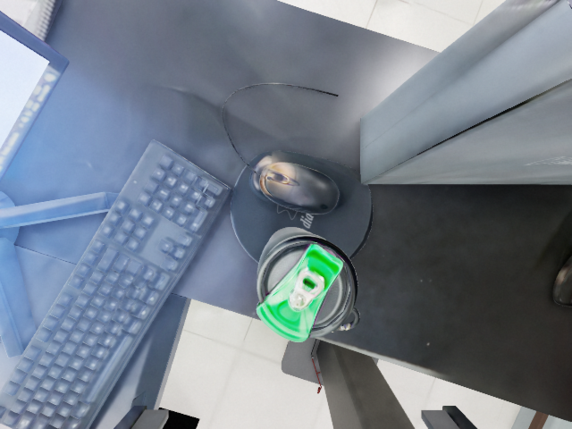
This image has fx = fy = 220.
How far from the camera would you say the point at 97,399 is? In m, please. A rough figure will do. I'd estimate 0.31 m.
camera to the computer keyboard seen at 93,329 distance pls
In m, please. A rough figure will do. The computer keyboard seen at 93,329 sits about 0.30 m away.
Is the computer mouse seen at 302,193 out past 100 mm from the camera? yep
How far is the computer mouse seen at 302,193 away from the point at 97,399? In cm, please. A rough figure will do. My estimate is 40 cm.
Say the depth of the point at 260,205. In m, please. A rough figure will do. 0.33 m, roughly.
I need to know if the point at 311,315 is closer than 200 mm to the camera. yep
